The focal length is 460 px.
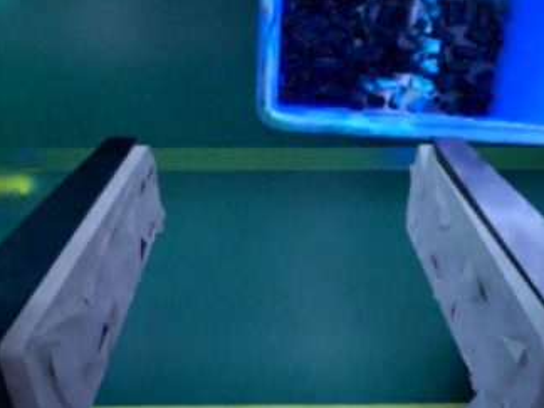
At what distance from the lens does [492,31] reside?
67.1 cm

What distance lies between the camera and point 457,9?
2.134ft

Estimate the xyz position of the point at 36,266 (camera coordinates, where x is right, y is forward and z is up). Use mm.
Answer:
(-22, 43, -6)

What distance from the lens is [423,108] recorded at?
0.70 meters

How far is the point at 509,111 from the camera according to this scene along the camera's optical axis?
2.089 ft

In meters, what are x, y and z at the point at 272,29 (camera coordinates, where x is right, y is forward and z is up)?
(0.002, 0.483, 0.183)

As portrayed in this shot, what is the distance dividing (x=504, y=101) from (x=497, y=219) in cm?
69.6

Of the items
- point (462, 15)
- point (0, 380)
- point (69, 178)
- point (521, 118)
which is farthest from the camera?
point (462, 15)

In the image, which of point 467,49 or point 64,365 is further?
point 467,49

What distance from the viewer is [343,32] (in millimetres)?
664

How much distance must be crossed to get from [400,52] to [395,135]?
24.7 cm

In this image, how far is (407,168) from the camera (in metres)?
1.06

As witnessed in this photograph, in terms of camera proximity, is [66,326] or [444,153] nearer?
[66,326]

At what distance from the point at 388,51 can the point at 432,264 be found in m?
0.66

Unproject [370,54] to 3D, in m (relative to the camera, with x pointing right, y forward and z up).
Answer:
(0.148, 0.685, 0.224)

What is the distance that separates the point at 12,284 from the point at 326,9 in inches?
26.34

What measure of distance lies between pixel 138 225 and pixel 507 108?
0.69 meters

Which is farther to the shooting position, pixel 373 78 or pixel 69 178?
pixel 373 78

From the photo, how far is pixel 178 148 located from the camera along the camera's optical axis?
1.06 m

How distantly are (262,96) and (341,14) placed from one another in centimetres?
26.9

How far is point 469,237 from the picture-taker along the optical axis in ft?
0.16

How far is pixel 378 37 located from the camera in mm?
660

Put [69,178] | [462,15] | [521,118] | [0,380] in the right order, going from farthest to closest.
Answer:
[462,15]
[521,118]
[69,178]
[0,380]
